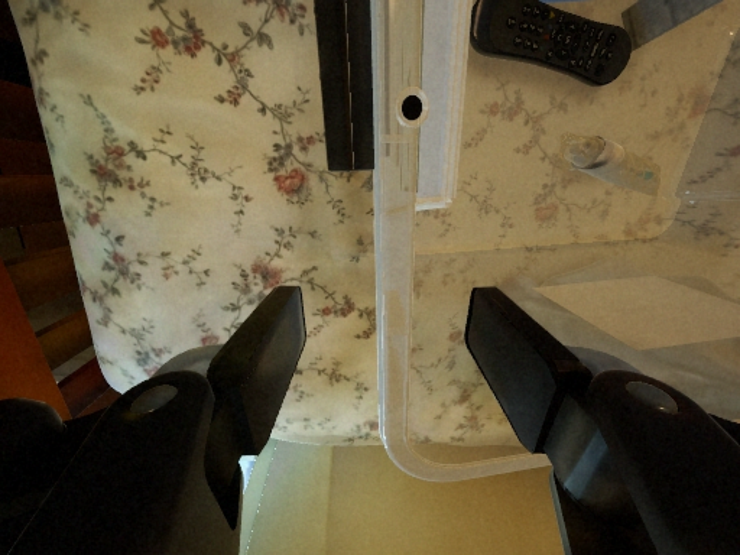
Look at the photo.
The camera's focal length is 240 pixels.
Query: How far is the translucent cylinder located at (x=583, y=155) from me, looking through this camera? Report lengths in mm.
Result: Close to 295 mm.
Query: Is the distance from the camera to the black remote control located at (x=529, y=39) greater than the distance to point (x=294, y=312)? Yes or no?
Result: yes
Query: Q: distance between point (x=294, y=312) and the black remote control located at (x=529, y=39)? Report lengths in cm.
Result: The distance is about 37.2 cm.
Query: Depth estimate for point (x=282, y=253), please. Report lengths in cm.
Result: Point (x=282, y=253) sits about 30.8 cm away.
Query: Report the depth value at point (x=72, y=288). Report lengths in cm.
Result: Looks like 34.1 cm.
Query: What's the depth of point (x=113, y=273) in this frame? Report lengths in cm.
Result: About 30.3 cm from the camera.
